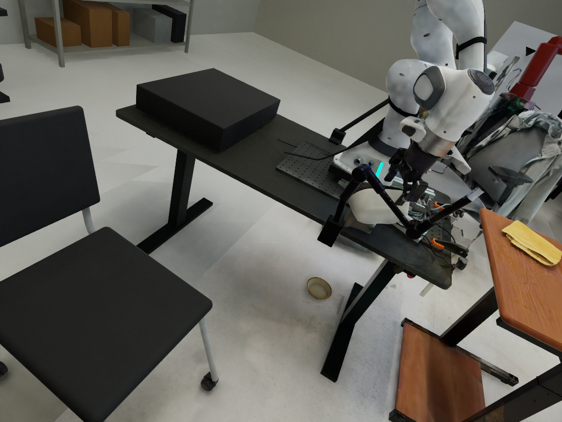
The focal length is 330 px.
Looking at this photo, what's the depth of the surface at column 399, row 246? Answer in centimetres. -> The estimated depth of the surface at column 399, row 246 from the camera is 100.5 cm.
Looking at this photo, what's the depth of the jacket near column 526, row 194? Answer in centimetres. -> The estimated depth of the jacket near column 526, row 194 from the camera is 159.2 cm.
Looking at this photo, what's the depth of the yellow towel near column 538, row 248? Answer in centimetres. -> The estimated depth of the yellow towel near column 538, row 248 from the camera is 112.0 cm.
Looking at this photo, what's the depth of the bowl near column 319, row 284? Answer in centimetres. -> The estimated depth of the bowl near column 319, row 284 from the camera is 173.5 cm.
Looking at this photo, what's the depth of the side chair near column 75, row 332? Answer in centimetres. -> The estimated depth of the side chair near column 75, row 332 from the camera is 77.5 cm.
